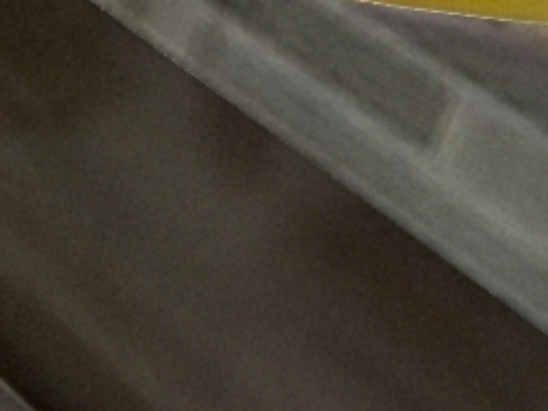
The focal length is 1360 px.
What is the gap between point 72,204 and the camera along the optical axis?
327mm

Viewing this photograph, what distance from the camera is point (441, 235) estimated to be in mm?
230

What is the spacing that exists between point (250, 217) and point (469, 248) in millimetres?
74

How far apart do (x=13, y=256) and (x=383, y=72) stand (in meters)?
0.157

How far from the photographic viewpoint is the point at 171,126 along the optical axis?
0.296 m

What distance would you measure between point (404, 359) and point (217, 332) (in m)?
0.051

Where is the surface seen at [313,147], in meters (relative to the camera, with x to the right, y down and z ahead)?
(0.007, -0.010, 0.240)

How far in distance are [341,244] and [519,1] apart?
16.9 centimetres

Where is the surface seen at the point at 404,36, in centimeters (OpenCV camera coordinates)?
(2.1, -2.7, 21.9)

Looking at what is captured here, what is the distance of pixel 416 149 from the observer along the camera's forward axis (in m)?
0.226

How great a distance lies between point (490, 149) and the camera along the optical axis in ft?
0.713

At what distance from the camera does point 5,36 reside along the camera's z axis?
1.051 feet

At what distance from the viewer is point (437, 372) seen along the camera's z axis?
0.274m

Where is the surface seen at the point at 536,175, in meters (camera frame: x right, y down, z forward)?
(0.040, -0.005, 0.214)

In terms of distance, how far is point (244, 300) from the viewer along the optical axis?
30.1 cm

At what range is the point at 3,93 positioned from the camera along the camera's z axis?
1.078 ft

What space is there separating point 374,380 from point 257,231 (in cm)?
3.9
